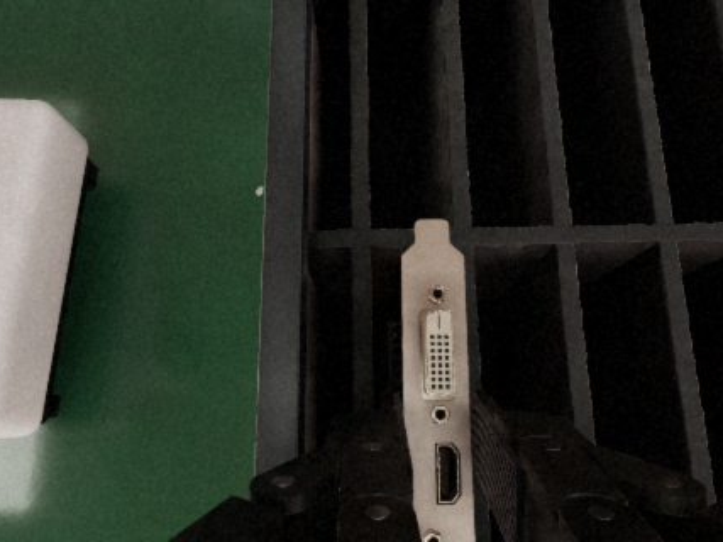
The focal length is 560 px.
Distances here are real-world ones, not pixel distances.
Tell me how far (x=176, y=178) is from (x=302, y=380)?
3.471 feet

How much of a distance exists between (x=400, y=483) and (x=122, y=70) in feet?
4.326

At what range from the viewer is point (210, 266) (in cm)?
110.5

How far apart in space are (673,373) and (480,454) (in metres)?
0.102

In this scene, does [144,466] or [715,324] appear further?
[144,466]

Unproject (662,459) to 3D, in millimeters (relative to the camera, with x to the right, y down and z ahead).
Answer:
(113, 71, 209)

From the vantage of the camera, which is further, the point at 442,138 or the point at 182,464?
the point at 182,464

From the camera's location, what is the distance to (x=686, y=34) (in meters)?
0.258

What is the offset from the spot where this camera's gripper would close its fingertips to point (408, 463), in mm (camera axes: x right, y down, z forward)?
(-11, -6, -50)

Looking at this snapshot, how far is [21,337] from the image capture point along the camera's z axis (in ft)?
2.834

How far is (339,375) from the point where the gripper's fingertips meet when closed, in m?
0.161

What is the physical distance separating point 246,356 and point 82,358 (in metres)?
0.307

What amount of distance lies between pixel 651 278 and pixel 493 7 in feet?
0.523

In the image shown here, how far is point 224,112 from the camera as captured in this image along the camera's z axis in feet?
3.898

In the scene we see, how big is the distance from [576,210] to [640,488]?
222 millimetres

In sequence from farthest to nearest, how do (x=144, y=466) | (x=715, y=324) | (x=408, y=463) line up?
(x=144, y=466) → (x=715, y=324) → (x=408, y=463)

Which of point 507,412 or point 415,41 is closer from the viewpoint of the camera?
point 507,412

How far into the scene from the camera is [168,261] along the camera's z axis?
1108 mm

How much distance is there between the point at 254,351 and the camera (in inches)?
41.87

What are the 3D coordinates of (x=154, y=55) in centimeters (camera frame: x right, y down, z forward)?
(-44.7, -46.7, 122.3)

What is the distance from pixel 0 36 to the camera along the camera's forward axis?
1.236m

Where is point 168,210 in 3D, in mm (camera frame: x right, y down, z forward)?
(-388, -121, 1134)

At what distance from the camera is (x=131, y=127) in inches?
46.47

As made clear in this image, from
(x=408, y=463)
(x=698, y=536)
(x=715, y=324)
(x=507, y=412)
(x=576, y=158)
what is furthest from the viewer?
(x=576, y=158)

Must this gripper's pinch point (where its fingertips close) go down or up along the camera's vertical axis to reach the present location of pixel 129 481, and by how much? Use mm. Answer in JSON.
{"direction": "down", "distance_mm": 332}

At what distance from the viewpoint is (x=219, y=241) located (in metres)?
1.118

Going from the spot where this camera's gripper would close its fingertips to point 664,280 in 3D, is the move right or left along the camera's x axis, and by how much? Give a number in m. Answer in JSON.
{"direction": "right", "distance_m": 0.092}
